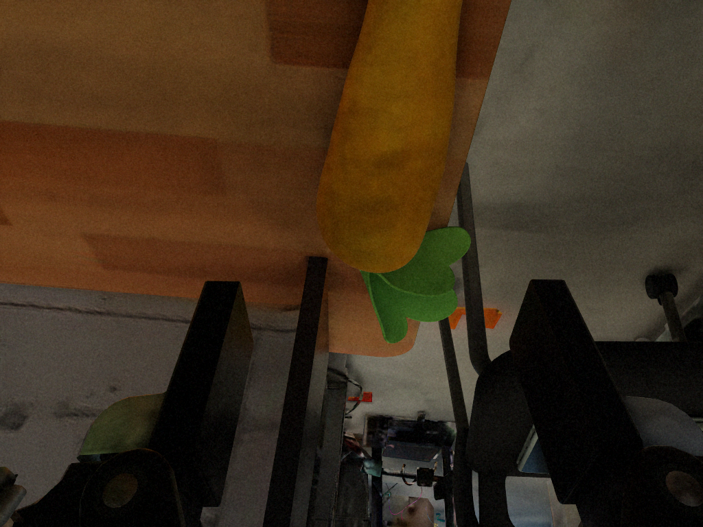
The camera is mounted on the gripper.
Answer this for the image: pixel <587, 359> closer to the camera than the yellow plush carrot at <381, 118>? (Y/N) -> Y.
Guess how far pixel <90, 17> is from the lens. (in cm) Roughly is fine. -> 14 centimeters.
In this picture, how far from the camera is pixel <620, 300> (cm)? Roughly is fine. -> 120 centimeters.
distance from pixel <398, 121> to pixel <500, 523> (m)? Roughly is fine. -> 0.81 meters.
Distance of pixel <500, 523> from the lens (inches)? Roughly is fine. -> 30 inches.
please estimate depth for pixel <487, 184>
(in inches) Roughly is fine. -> 37 inches.
